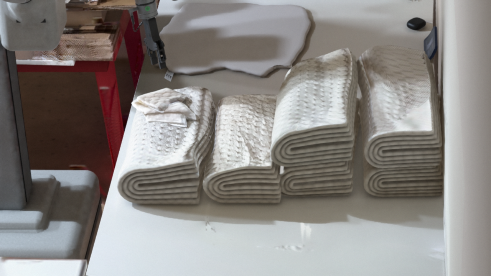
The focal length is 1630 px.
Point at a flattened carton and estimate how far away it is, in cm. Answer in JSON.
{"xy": [121, 8], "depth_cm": 544.4}
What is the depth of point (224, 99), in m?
4.678
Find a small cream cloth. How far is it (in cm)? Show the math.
Position in the image: (161, 108)
Opposite edges: (131, 102), (189, 108)
Size in pixels = sqrt((189 - 131)^2 + (108 - 102)^2) = 58 px
True size ≈ 17.2 cm
Distance = focal length * true size / size in pixels = 1630 * 17.2 / 58 = 483.4 cm
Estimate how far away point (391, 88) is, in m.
4.489
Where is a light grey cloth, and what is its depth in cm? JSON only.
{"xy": [234, 40], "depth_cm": 517.0}
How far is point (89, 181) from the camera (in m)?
5.597
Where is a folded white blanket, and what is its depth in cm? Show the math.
Position in the image: (394, 115)
Opposite edges: (362, 109), (438, 102)
Size in pixels = sqrt((438 - 362)^2 + (109 - 102)^2) = 76 px
True size ≈ 20.8 cm
Distance = focal length * true size / size in pixels = 1630 * 20.8 / 76 = 446.1 cm
